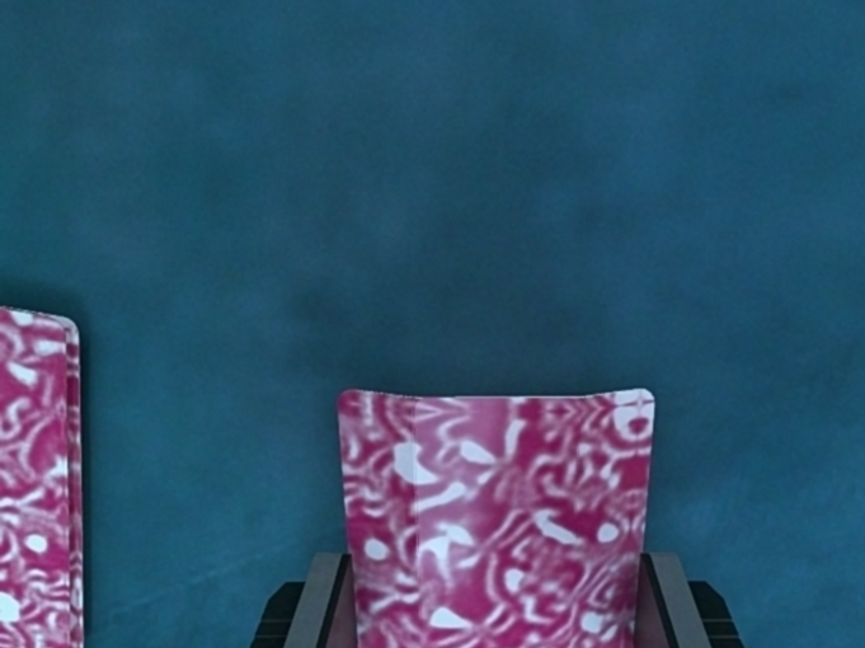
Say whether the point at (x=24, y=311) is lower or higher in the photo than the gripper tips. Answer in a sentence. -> In the photo, the point at (x=24, y=311) appears higher than the gripper tips.
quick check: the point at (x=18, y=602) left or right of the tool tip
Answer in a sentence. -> Relative to my fingers, the point at (x=18, y=602) is on my left.
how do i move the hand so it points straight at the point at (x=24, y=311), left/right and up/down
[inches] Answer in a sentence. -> Centering the claw on the point at (x=24, y=311) means moving it 3.7 in left and 1.9 in up.
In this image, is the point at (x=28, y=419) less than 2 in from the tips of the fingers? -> No
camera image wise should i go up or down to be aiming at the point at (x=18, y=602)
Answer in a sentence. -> For the fingers to point right at the point at (x=18, y=602), the wrist-cam view says move down.
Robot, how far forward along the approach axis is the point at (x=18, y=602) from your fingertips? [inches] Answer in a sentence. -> Depth-wise, along the approach, the point at (x=18, y=602) lies in front of the fingers by 1.0 in.
